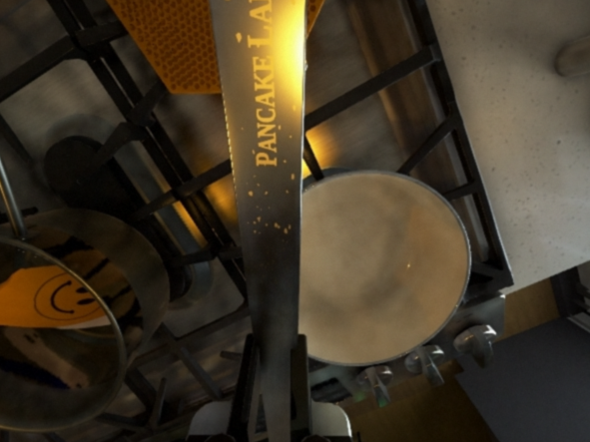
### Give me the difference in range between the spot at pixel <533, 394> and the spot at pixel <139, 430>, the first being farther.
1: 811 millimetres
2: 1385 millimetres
1

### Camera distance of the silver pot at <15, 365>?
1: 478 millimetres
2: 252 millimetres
2

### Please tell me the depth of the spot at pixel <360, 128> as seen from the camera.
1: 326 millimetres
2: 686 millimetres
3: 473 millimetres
1

